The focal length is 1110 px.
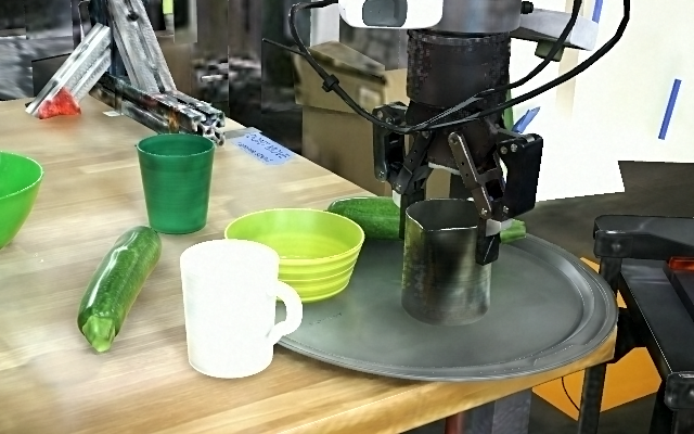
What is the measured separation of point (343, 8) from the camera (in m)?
0.780

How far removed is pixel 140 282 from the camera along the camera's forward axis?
0.920 meters

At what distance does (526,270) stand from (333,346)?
0.236 metres

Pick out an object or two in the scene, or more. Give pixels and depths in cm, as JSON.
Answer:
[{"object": "dark grey metal container", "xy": [434, 238], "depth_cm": 82.6}, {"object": "white mug", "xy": [223, 323], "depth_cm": 80.0}, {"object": "dark green cup", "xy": [169, 184], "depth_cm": 105.1}, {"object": "green zucchini", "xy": [113, 310], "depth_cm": 85.9}]

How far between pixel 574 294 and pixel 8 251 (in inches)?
20.31

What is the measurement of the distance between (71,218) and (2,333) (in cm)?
25.0

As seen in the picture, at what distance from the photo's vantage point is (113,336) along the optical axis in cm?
85.4

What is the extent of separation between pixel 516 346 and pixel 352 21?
29.1 cm

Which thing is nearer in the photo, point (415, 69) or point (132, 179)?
point (415, 69)

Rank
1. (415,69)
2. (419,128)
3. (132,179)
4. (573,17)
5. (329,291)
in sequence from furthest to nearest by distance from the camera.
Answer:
1. (132,179)
2. (329,291)
3. (415,69)
4. (419,128)
5. (573,17)

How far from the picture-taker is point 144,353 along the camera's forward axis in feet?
2.800

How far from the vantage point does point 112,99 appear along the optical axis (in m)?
1.480

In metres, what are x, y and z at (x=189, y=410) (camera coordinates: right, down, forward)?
(-0.110, 0.135, 0.777)

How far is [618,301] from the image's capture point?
276.3 centimetres

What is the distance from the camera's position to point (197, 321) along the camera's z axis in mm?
808

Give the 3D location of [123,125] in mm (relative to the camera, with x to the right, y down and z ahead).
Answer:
(-285, -116, 1415)

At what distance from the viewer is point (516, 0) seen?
2.552 feet

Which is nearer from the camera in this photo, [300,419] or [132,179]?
[300,419]
